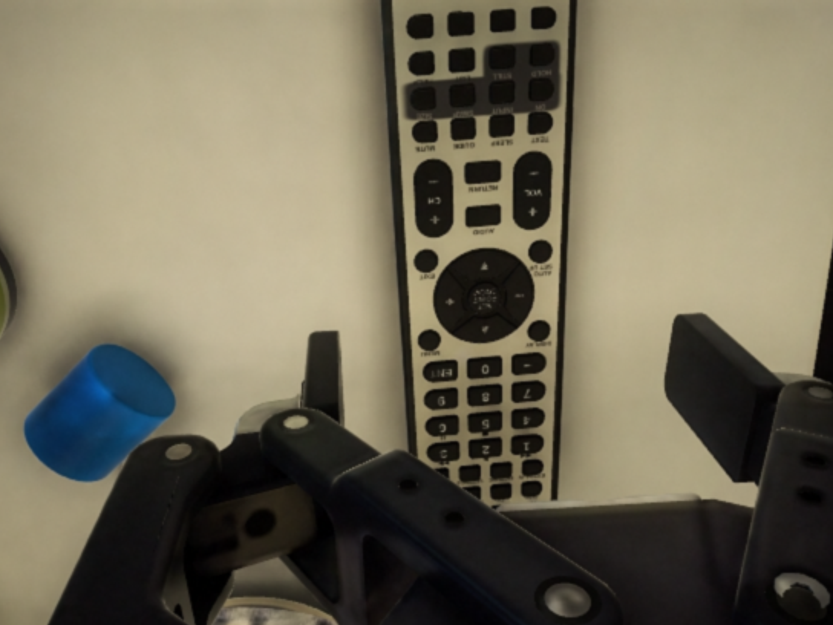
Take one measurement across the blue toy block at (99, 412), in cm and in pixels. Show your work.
Actual span ~ 4.2 cm
Edge pixels: (47, 465), (149, 363)
Apparent span = sqrt((149 - 47)**2 + (465 - 363)**2) = 144 px
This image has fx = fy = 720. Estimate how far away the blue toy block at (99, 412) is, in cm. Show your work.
Depth = focal length * actual span / apparent span = 720 * 4.2 / 144 = 21.0 cm
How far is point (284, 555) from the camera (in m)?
0.120
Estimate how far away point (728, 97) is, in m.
0.215
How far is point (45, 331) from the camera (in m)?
0.228
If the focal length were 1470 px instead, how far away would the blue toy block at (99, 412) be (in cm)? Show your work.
Depth = focal length * actual span / apparent span = 1470 * 4.2 / 144 = 42.9 cm
